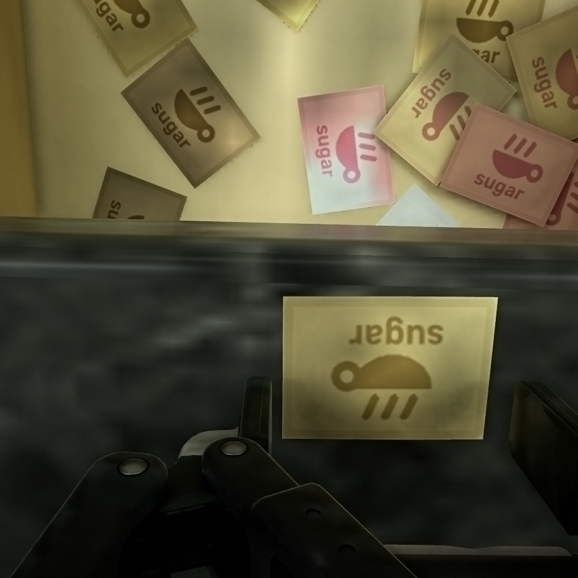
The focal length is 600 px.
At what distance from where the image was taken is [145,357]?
16.9 centimetres

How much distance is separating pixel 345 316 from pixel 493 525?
0.273 ft

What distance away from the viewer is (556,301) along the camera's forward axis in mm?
167

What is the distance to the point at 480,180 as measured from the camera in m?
0.303

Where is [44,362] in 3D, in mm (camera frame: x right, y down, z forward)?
(-69, 21, 168)

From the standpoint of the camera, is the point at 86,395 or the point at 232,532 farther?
the point at 86,395

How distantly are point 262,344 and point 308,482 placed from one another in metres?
0.046

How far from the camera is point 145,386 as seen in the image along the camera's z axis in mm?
171

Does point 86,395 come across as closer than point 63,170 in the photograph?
Yes

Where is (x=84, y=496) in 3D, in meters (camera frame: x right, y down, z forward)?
(-0.035, 0.035, 0.100)

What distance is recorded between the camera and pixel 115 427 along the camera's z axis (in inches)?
6.84

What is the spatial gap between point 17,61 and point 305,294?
0.210m

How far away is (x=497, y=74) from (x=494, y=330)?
17.9 cm

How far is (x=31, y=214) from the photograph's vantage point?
0.996 ft

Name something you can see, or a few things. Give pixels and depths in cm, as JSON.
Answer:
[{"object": "brown packet", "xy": [165, 101], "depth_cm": 29.7}, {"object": "sugar packets", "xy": [464, 110], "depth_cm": 29.7}]

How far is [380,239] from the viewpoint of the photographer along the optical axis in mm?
173

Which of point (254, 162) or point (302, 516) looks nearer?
point (302, 516)

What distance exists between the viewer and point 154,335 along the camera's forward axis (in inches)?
6.57
